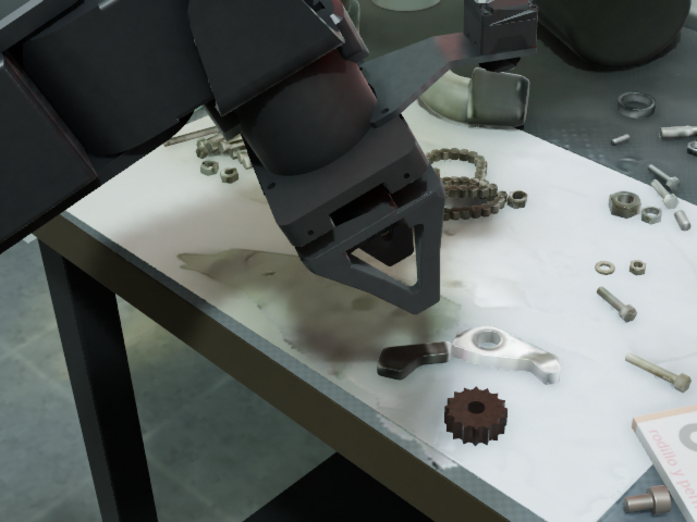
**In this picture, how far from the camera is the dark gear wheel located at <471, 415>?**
That's 60.9 centimetres.

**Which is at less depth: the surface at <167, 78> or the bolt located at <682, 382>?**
Going with the surface at <167, 78>.

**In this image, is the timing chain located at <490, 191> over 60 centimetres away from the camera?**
Yes.

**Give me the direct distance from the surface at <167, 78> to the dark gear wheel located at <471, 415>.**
My estimate is 24.7 centimetres.

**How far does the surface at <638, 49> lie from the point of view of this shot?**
Looks like 90.6 centimetres.

